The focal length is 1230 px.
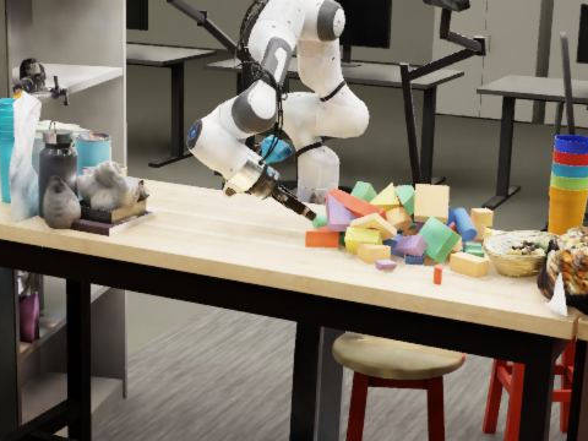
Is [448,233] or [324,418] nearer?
[448,233]

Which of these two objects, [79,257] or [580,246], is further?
[79,257]

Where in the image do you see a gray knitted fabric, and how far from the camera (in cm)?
(105, 192), 286.3 cm

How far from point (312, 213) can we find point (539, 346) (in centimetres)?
69.9

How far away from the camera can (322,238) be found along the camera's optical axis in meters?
2.742

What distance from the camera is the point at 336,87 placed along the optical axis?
319.6cm

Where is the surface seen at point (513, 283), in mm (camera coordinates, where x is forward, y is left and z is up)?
(2543, -455, -131)

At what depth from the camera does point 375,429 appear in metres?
4.175

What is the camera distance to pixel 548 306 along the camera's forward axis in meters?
2.382

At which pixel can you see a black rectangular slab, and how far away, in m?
[87,212], 2.827 m

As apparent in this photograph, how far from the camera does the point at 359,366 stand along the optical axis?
2.952 metres

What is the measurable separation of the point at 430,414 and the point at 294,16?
3.332 ft

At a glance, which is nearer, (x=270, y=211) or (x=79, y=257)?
(x=79, y=257)

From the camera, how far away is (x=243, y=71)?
3634 mm

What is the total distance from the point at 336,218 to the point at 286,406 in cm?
176.5

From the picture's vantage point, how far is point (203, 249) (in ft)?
8.881

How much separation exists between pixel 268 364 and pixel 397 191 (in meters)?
2.083

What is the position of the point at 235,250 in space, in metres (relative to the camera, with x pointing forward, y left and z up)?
(2.707, 0.128, -0.066)

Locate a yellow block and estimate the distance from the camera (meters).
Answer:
[352, 238], 2.677 meters

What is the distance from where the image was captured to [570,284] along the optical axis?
2349mm
